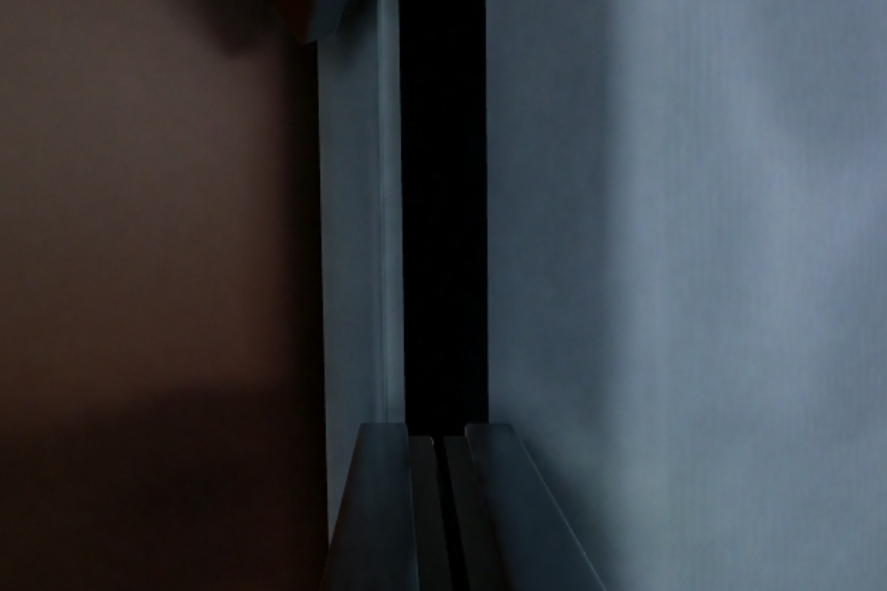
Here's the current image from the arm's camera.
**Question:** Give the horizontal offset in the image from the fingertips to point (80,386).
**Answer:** Left 3.6cm.

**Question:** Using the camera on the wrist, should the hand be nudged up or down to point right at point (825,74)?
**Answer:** Up.

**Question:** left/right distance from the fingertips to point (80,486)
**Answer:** Left 3.6cm.

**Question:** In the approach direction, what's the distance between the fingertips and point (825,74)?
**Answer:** Roughly 0.6cm.

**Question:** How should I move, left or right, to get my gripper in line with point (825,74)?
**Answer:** Right.

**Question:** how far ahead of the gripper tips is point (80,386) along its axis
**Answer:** Roughly 2.0cm.

